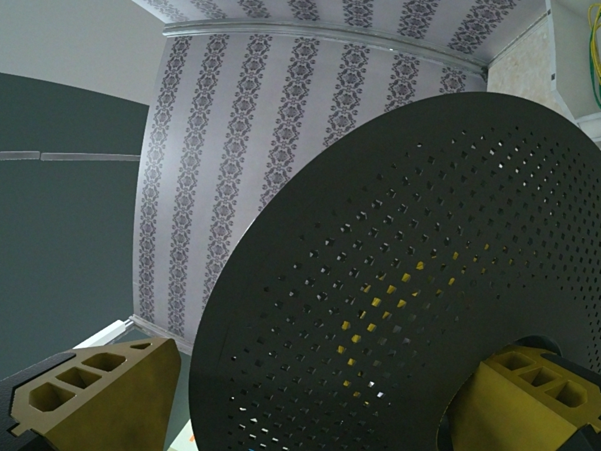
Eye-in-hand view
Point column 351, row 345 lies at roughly 0.064 metres from the camera.
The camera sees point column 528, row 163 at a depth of 0.063 metres.
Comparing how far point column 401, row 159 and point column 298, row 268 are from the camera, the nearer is point column 401, row 159.
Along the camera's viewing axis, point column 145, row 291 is 0.900 metres out.
